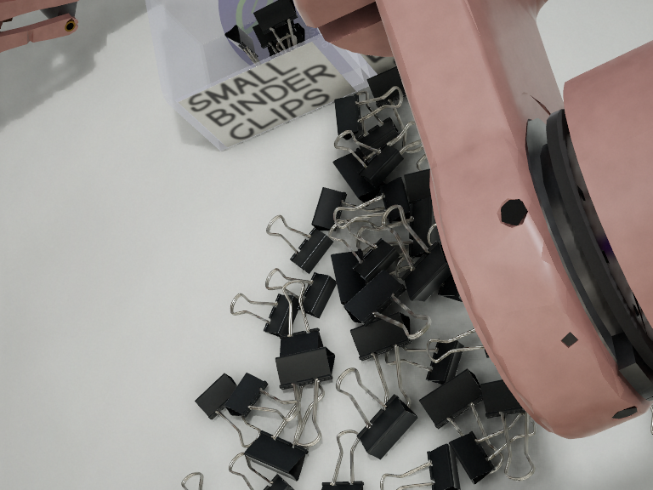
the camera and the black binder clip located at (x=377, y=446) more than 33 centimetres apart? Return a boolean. True
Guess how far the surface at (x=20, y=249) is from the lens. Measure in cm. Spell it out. Eighty-six centimetres
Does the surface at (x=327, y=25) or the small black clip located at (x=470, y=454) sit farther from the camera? The small black clip located at (x=470, y=454)
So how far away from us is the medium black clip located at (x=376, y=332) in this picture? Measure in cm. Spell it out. Seventy-four centimetres
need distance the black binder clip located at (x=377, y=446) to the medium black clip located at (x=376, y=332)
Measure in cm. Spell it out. Five centimetres
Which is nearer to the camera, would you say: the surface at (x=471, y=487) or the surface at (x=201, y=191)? The surface at (x=471, y=487)
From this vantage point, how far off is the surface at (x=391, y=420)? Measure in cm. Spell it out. Seventy-two centimetres
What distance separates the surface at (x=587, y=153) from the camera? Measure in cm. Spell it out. Thirty centimetres
